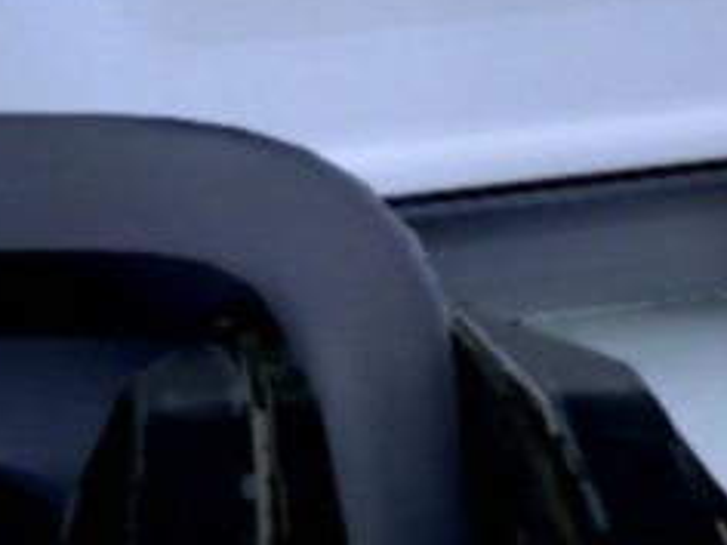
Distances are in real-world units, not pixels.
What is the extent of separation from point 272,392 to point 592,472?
0.79 inches

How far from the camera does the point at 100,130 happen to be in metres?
0.107

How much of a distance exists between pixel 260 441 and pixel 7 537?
40mm

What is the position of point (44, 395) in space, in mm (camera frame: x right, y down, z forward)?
(-26, 10, 108)

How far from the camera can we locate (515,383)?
8.3cm

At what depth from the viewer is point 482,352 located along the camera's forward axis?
93 millimetres

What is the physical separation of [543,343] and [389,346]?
1.3 cm

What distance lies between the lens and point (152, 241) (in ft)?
0.336

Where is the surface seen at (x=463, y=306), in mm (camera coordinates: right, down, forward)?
(8, 3, 105)

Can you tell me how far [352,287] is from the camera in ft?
0.335

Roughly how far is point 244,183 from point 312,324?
14 mm

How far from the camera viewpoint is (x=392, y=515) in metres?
0.094

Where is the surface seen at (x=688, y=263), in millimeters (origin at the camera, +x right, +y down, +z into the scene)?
(40, -1, 167)

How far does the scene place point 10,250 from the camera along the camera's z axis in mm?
101

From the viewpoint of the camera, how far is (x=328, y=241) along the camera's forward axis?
0.104m

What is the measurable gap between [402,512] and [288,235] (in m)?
0.024

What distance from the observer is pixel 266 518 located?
0.223 feet
